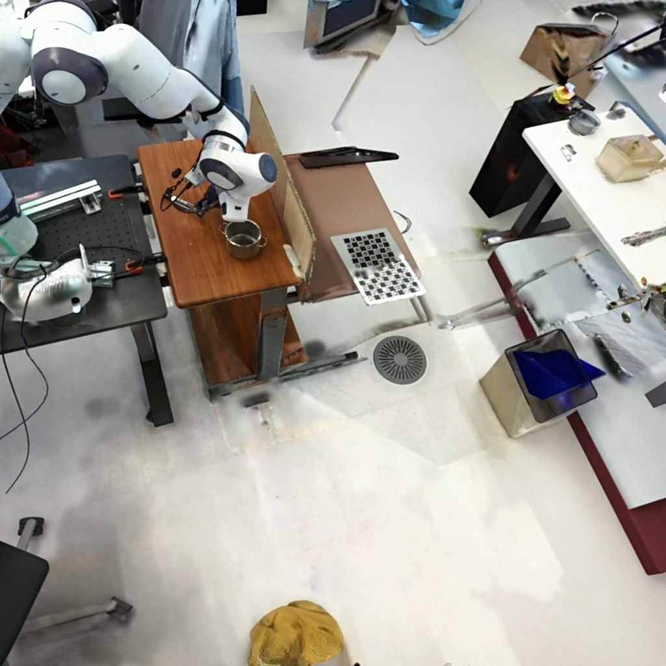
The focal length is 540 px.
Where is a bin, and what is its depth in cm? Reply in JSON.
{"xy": [536, 371], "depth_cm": 208.8}
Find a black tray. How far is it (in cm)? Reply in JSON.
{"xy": [358, 156], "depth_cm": 193.7}
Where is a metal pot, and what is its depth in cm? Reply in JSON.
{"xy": [248, 249], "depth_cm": 146.8}
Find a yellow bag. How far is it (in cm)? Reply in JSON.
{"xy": [290, 635], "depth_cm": 163.9}
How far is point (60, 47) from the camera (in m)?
0.923
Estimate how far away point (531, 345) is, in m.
2.213
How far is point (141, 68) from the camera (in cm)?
100.9
